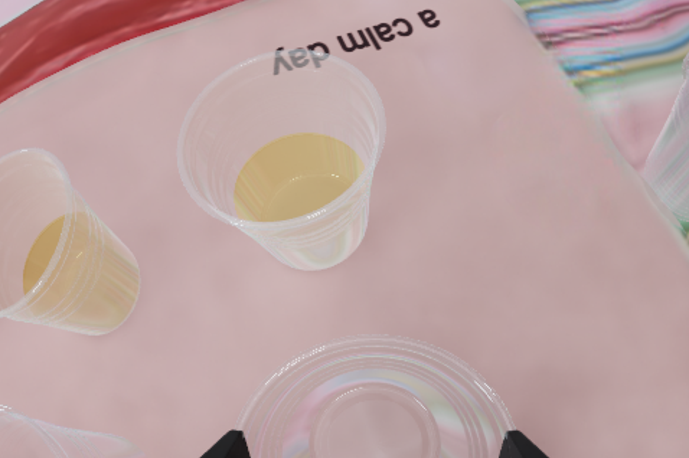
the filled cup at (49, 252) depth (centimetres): 16.7
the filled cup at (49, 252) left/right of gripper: left
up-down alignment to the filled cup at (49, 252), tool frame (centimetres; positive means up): +0.8
